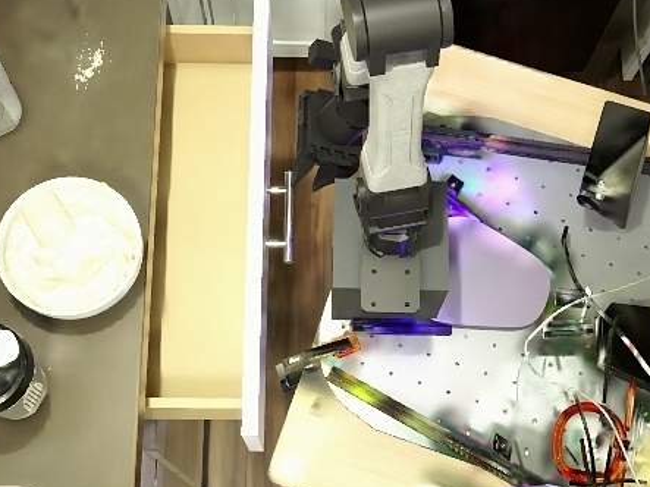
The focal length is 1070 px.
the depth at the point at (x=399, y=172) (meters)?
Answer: about 1.14 meters
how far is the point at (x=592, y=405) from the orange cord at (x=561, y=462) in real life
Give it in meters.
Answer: about 0.09 meters
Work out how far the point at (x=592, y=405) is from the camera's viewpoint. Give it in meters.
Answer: about 1.40 meters
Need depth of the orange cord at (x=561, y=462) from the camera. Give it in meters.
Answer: about 1.38 meters
